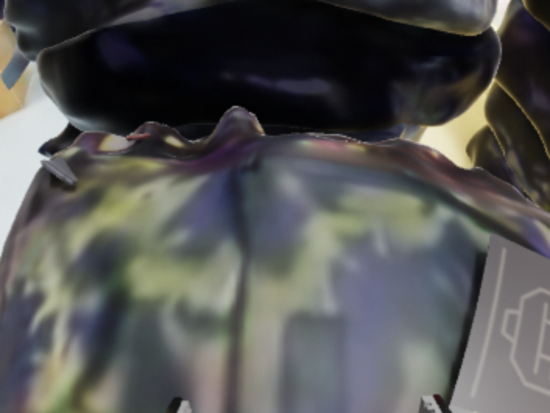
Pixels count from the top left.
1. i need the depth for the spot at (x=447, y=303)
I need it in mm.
~180 millimeters
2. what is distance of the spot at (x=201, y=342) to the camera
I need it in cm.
~17.3 centimeters
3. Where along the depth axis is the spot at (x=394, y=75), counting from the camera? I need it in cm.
~31.5 centimeters
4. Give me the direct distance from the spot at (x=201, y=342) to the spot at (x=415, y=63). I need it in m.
~0.301 meters
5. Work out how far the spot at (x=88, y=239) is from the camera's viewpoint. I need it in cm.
~21.3 centimeters
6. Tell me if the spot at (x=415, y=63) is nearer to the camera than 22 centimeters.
no
